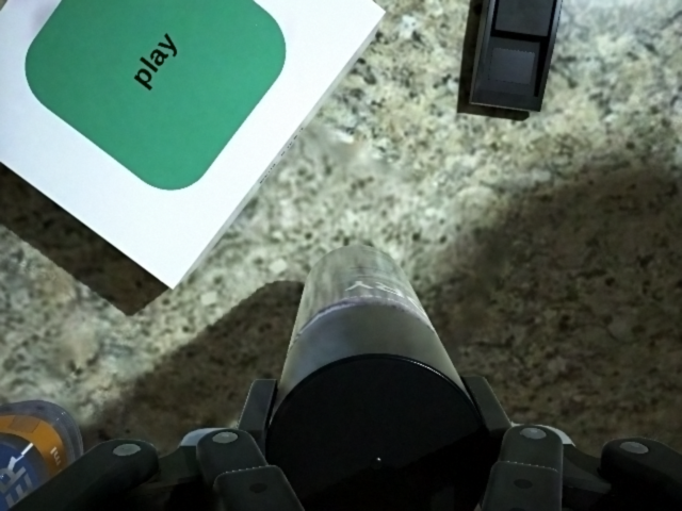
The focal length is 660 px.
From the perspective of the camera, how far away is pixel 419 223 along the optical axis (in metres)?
0.38

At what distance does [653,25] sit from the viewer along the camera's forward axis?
37.0 cm

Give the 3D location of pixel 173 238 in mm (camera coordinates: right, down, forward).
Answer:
(-79, -8, 311)

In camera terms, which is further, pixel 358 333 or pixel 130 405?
pixel 130 405

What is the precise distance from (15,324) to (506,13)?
0.33 m

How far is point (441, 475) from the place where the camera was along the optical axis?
15.0 centimetres

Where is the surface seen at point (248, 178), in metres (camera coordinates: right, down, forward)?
(-0.043, -0.036, 0.308)

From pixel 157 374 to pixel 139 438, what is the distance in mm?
42

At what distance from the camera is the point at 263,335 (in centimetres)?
39.0

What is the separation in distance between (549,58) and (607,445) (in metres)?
0.27

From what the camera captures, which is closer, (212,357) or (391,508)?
(391,508)

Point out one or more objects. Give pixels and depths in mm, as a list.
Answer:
- bottle (337, 289): 221 mm
- black spirit level (519, 76): 362 mm

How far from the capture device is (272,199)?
0.38 m

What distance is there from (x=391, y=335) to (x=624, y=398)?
0.30 metres

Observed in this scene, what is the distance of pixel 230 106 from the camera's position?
0.30 metres

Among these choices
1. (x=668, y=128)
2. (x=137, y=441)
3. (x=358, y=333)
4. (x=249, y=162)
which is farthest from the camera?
(x=668, y=128)

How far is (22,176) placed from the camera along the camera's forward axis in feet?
1.00

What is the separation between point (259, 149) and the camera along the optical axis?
0.31 metres
